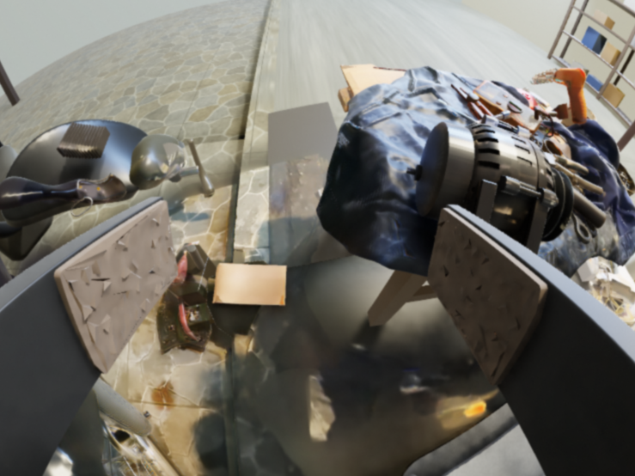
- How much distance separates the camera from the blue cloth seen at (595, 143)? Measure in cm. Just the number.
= 38.2
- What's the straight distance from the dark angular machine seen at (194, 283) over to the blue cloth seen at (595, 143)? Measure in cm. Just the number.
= 104.2
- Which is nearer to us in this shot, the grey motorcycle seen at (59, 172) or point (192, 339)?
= grey motorcycle seen at (59, 172)
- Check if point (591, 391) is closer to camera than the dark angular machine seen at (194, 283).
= Yes
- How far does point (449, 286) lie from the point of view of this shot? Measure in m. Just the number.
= 0.070
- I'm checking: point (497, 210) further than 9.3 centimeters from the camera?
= Yes
